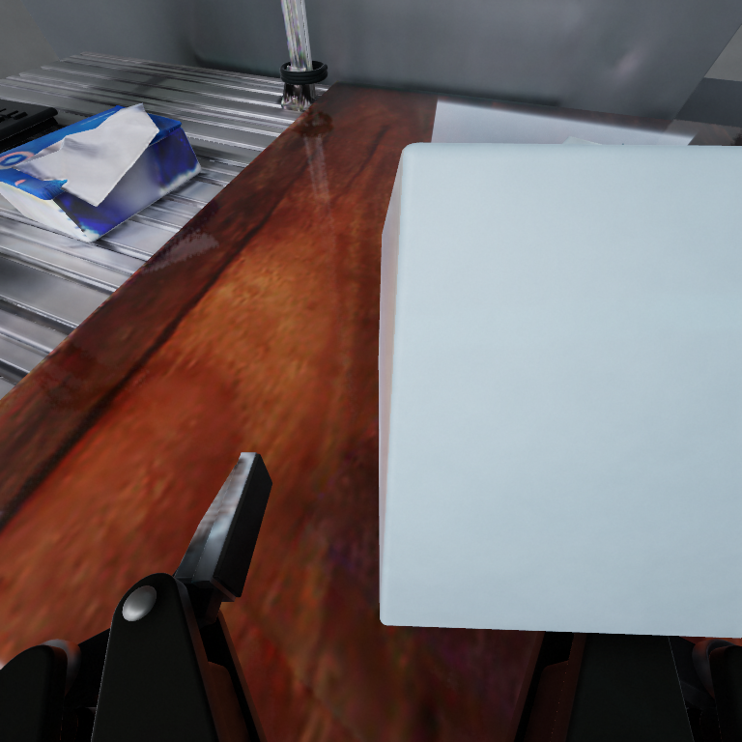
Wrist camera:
Input: What lateral offset separates the blue tissue pack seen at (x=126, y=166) from the gripper's fingertips?
Output: 19.9 cm left.
Input: Give the along-axis distance from the fingertip plane to the blue tissue pack.
Output: 21.1 cm.
Input: Can you see if pixel (x=131, y=349) is left of the fingertips? (Y/N)
Output: Y.
